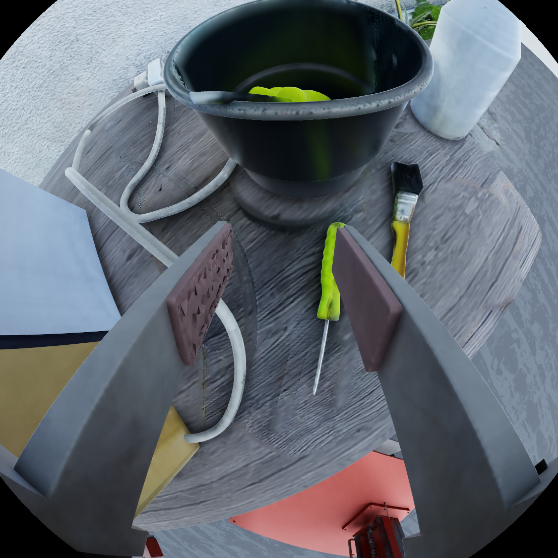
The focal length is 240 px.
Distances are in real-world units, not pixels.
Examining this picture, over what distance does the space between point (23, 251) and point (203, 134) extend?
22.2 cm

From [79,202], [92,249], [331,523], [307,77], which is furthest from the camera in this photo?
[331,523]

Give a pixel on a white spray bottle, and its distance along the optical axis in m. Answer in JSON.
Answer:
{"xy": [459, 100], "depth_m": 0.130}

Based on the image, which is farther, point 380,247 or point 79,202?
point 79,202

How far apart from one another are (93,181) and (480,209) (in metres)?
0.49

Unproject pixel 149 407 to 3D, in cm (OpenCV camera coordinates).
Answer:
(-2.2, 2.3, 3.3)

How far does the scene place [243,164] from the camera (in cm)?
15.3

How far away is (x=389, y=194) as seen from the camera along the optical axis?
0.20m

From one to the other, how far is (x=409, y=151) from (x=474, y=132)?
134.2 centimetres

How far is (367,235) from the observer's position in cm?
19.5

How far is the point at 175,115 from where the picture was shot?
239 millimetres

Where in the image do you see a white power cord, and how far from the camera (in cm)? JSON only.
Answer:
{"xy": [87, 190], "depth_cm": 11.8}

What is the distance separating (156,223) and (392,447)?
3.109 ft

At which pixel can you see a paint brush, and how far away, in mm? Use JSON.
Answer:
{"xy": [404, 191], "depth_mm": 184}

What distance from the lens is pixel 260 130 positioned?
99 millimetres

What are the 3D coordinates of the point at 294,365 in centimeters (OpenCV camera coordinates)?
(1.3, 7.2, 19.1)

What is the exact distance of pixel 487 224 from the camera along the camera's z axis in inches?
7.06

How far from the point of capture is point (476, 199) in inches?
7.21

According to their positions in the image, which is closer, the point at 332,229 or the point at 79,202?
the point at 332,229

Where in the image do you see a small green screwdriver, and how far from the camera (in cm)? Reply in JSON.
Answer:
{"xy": [328, 287], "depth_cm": 17.8}

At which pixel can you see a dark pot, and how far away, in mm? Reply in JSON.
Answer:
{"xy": [287, 44], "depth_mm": 143}

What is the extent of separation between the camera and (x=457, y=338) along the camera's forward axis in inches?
6.86
